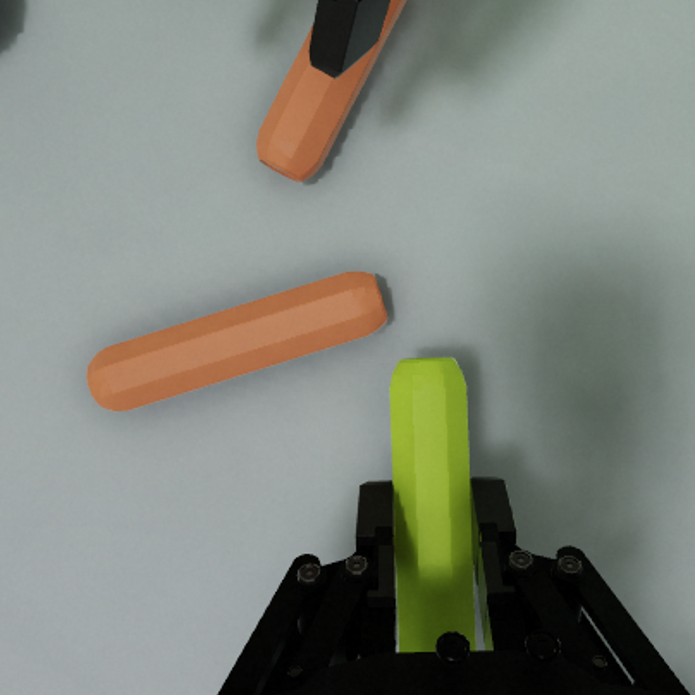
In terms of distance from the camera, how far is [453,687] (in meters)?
0.126

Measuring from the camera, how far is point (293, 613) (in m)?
0.146

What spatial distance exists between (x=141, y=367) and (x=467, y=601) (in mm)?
104

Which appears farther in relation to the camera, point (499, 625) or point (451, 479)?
point (451, 479)

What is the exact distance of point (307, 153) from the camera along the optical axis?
0.655ft

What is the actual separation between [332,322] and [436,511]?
0.190 ft

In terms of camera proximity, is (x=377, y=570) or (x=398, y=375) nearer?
(x=377, y=570)

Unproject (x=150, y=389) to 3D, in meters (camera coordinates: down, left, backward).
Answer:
(0.011, 0.054, -0.204)

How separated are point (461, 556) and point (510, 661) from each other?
4.5cm

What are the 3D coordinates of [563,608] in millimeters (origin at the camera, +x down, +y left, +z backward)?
(51, -42, -141)

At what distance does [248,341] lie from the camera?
0.200 meters

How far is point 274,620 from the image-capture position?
145 mm

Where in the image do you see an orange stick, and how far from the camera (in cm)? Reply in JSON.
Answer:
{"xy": [224, 332], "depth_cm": 20.0}

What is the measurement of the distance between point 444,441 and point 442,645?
53 millimetres

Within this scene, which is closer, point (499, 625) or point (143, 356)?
point (499, 625)

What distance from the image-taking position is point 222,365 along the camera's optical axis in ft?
0.663

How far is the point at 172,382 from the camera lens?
0.204 m

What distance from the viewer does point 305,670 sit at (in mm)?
135
